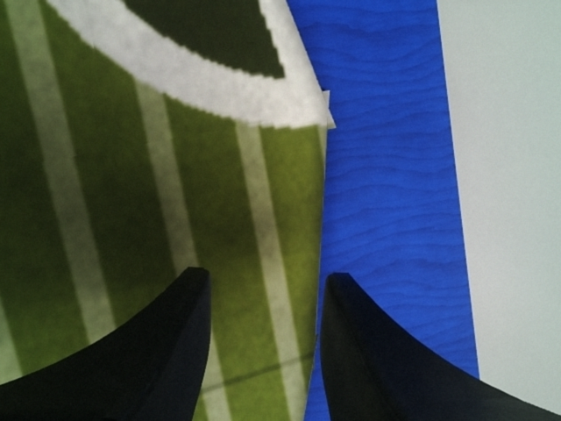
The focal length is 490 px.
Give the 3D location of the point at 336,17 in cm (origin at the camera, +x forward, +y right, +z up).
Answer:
(15.3, 1.7, 6.0)

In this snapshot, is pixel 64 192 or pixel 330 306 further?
pixel 64 192

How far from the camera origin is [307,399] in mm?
167

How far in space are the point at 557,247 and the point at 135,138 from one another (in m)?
0.242

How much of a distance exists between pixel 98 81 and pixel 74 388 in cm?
9.1

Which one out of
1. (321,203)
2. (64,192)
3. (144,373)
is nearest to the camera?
(144,373)

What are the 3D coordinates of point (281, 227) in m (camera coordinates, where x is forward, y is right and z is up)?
(0.152, 0.000, -0.005)

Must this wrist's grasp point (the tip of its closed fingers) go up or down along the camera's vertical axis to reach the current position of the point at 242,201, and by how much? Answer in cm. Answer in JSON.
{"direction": "up", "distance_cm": 2.6}

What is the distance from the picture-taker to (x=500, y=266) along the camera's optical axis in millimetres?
268

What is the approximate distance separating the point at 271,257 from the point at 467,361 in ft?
0.282

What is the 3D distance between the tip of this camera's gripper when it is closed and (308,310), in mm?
37

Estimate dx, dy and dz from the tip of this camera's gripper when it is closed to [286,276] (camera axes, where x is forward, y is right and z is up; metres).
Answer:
(0.029, 0.005, 0.002)

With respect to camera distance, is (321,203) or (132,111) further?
(321,203)

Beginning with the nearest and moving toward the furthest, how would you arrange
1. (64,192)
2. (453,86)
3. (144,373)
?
(144,373), (64,192), (453,86)

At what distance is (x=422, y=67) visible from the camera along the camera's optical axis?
0.530 ft

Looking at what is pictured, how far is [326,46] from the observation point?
15.4 centimetres

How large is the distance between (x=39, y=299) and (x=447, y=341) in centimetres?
13.4

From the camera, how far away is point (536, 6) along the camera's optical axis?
9.99 inches

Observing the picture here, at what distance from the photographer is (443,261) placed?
0.564ft

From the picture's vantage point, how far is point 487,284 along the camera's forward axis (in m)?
0.268

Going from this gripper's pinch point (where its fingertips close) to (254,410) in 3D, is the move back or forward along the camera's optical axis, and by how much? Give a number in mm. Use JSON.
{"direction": "forward", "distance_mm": 32}

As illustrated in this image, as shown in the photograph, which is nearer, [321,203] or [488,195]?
[321,203]

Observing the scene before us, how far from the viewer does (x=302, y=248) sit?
15.5 cm

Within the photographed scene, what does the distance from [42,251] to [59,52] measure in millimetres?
52

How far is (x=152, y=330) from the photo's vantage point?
0.285 feet

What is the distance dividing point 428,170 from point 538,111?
13.5 centimetres

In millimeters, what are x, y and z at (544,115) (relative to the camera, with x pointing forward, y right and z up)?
(263, 140, 51)
